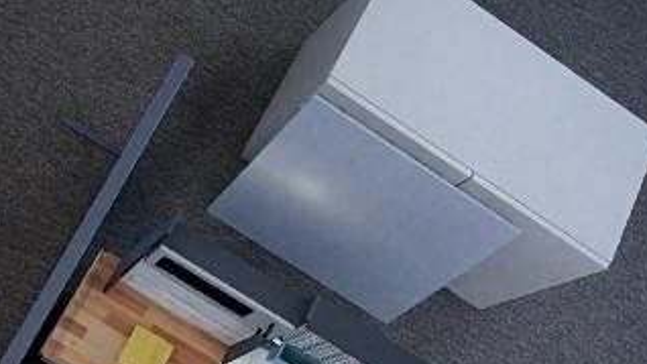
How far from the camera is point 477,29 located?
3.086 m

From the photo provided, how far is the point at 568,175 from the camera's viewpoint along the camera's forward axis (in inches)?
121.15

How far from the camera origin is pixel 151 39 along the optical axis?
3509 millimetres

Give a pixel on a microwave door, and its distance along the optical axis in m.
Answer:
(222,291), 2.363 m

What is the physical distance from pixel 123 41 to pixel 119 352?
3.703ft

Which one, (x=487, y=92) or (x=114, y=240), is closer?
(x=487, y=92)

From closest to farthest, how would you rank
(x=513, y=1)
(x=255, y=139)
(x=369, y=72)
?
(x=369, y=72) < (x=255, y=139) < (x=513, y=1)

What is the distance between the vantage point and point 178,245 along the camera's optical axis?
231.1 centimetres

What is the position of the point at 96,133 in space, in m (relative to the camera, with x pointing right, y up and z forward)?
(-0.657, 0.142, 3.368)

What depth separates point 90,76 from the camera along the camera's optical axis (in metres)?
3.405

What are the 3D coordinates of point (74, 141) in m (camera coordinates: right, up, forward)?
(-0.715, 0.117, 3.336)

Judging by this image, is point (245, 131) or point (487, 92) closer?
point (487, 92)

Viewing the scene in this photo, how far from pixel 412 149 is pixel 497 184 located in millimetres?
237

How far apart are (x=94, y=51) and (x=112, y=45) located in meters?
0.060

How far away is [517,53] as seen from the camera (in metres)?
3.117

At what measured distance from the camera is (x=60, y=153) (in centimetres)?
331.1

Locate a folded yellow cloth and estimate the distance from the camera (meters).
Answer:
[143,354], 2.716 meters

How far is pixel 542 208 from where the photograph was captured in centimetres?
301.9

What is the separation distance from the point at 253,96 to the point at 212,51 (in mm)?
186
